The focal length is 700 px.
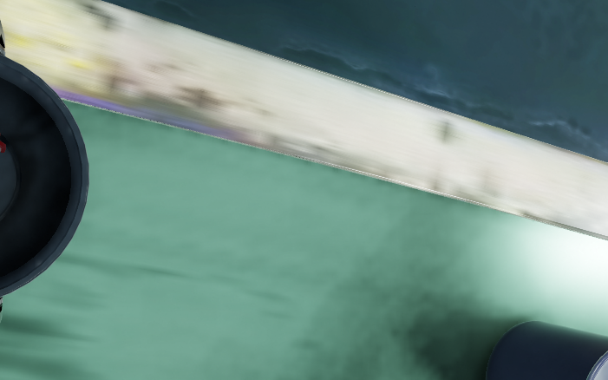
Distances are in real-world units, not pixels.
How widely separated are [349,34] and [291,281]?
0.125m

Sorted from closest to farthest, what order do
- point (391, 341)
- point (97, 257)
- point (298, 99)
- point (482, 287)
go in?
point (97, 257) < point (298, 99) < point (391, 341) < point (482, 287)

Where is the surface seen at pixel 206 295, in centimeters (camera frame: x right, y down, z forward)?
(-4.5, 4.8, 32.0)

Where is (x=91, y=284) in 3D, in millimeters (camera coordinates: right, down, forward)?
(-91, 40, 299)

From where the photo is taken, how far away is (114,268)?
0.994 feet

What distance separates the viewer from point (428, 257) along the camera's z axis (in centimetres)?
37.0

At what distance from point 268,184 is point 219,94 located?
4.9 cm

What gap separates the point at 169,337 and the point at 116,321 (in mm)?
25

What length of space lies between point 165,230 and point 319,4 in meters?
0.132

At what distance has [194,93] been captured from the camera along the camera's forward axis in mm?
313

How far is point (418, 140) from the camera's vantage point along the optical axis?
14.23 inches

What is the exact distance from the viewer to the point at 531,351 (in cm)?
36.1

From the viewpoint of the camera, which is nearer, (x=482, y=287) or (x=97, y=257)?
(x=97, y=257)

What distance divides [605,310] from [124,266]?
0.288 meters

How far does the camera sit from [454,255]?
1.237ft

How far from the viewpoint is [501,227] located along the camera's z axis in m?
0.390

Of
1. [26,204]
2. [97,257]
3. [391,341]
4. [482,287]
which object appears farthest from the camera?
[482,287]

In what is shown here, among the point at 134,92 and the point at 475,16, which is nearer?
the point at 134,92

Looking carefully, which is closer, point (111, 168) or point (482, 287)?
point (111, 168)

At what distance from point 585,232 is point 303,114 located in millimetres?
191

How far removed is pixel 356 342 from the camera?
1.154 ft

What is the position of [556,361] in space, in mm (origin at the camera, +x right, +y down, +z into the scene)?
(124, 84, 344)

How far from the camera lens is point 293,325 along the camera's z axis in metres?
0.338
